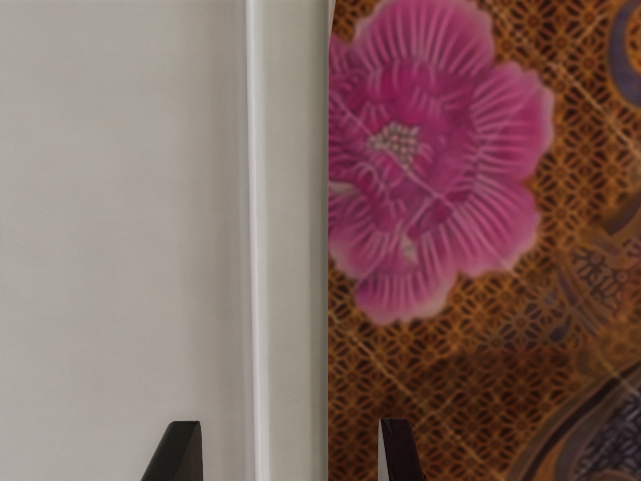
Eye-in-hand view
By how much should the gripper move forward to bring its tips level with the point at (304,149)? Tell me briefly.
0.024 m or so.
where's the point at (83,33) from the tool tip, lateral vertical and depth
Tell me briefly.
Shift 0.051 m left, 0.094 m up and 0.034 m forward.
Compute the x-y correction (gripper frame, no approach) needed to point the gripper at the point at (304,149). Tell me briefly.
Shift 0.003 m right and 0.067 m up.
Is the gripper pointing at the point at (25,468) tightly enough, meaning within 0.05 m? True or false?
false
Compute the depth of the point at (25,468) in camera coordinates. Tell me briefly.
Approximately 0.203 m.
